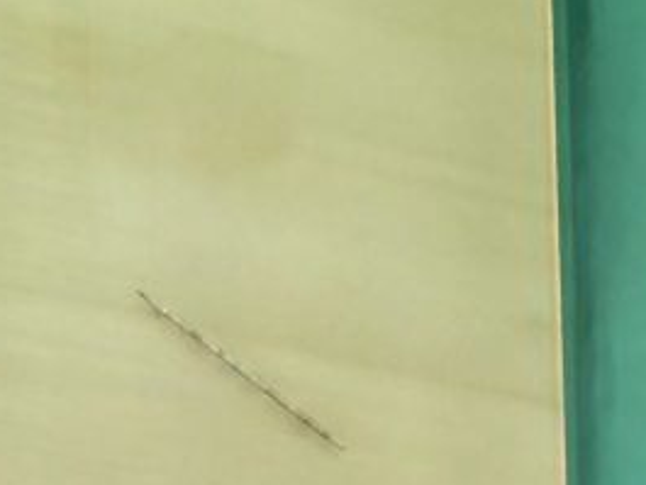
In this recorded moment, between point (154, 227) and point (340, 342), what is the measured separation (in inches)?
1.96

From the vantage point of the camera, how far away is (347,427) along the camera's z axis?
105.7 centimetres

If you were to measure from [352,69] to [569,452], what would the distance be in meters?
0.10

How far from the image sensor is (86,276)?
3.441 feet

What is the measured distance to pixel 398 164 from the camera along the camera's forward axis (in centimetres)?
110.1

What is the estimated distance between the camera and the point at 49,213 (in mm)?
1053

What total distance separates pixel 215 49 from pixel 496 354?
97 millimetres

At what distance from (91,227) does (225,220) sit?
34mm

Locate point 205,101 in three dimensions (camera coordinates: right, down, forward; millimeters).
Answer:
(-27, -33, 1087)

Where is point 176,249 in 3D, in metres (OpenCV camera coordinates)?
(-0.033, 0.002, 1.063)

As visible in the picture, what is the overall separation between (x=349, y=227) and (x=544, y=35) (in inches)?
3.35

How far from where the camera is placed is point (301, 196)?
1084 mm

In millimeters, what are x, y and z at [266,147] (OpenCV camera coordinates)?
(-13, -22, 1087)

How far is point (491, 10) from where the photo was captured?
1135 mm

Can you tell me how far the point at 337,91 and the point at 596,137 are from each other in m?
0.06

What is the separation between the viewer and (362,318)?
3.524 feet

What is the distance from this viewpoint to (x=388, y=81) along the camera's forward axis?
1.11 metres

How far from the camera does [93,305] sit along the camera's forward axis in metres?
1.05
